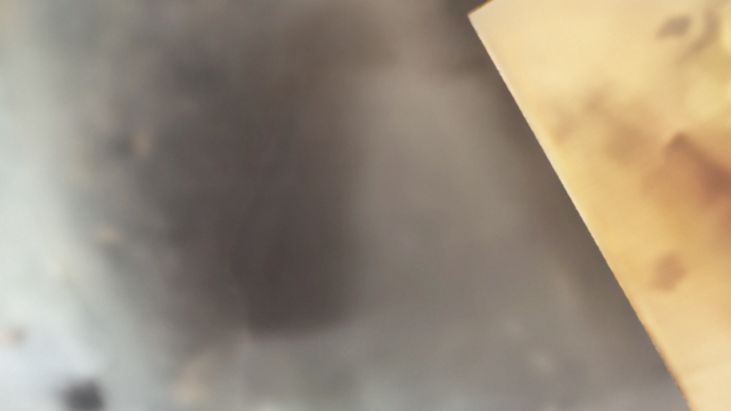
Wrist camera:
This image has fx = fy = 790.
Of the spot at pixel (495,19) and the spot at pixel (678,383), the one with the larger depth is the spot at pixel (678,383).
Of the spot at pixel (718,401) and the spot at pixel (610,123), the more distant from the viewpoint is the spot at pixel (718,401).
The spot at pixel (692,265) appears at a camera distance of 27 centimetres.
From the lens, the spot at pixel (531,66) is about 24 centimetres away.
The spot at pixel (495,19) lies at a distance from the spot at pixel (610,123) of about 5 centimetres.
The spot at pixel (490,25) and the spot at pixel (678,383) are 15 centimetres apart.
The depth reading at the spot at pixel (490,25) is 24 centimetres.
